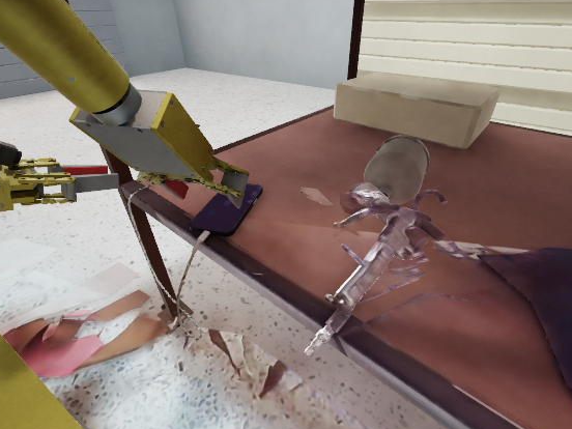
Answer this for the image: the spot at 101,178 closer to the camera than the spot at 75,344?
Yes.
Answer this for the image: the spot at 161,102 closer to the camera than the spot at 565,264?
Yes.
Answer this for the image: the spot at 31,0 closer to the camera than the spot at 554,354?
Yes.
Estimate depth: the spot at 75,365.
Around 79.5 centimetres.
